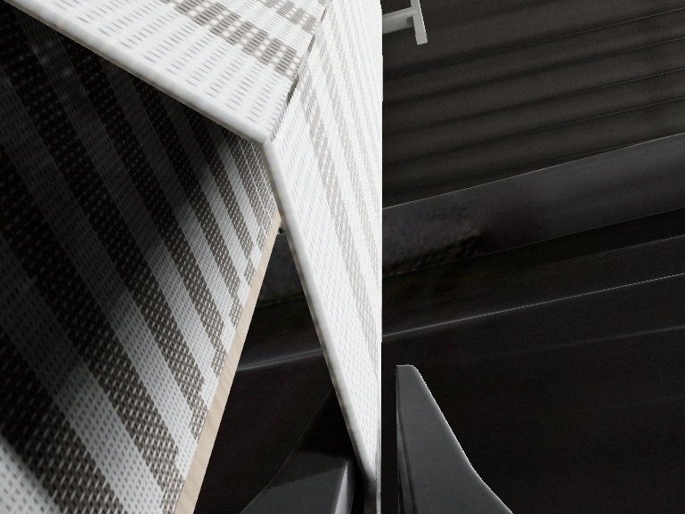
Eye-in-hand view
Input: what depth is point (266, 233) at
Use a full sentence.
Output: Measured from the camera, point (266, 233) is 0.257m away.
Input: From where the camera sits, does point (19, 374) lie nearer than point (269, 470)?
Output: yes
Input: What depth would a depth sensor at the camera report for point (252, 20)? Use a full sentence.
Output: Point (252, 20) has a depth from the camera of 0.079m.
Input: Check if point (540, 472) is closer to camera than point (325, 243).
Output: no
Input: I want to know how far point (261, 325) is from the camera. Use a full sentence.
Output: The distance from the camera to point (261, 325) is 1.880m.
